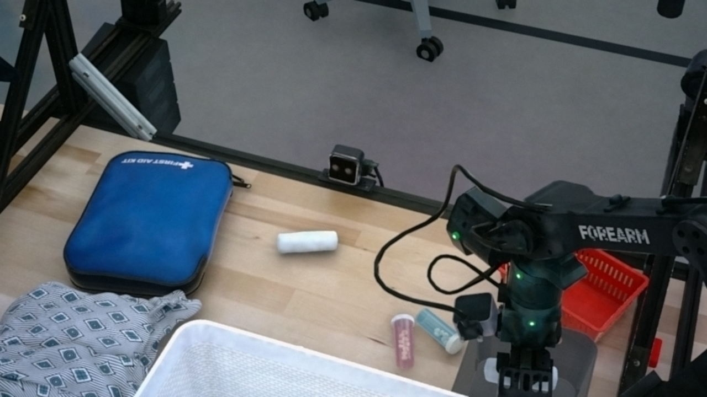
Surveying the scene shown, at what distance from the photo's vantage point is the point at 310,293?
4.058 ft

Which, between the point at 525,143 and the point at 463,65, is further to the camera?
the point at 463,65

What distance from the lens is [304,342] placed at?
3.874ft

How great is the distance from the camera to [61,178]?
1390 mm

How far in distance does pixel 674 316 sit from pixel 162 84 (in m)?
0.903

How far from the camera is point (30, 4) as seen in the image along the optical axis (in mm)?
1300

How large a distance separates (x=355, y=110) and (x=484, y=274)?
184.3cm

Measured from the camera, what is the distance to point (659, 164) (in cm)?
265.5

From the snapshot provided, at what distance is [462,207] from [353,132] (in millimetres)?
1765

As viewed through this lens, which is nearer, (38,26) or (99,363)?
(99,363)

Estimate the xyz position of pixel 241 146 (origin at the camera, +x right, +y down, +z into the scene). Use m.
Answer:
(-0.309, -0.144, 2.700)

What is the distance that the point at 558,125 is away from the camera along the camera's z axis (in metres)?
2.772

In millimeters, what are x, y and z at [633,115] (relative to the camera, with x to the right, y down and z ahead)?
(805, -239, 2806)

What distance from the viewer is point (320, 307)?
122.1 centimetres

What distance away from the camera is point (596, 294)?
4.056 ft

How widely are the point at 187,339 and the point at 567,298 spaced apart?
523mm

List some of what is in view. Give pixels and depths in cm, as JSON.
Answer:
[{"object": "small pink tube", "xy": [406, 329], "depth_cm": 116.4}, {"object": "small teal tube", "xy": [433, 325], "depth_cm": 117.2}, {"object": "white bandage roll", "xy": [303, 240], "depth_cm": 126.9}]

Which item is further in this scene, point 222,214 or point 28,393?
point 222,214
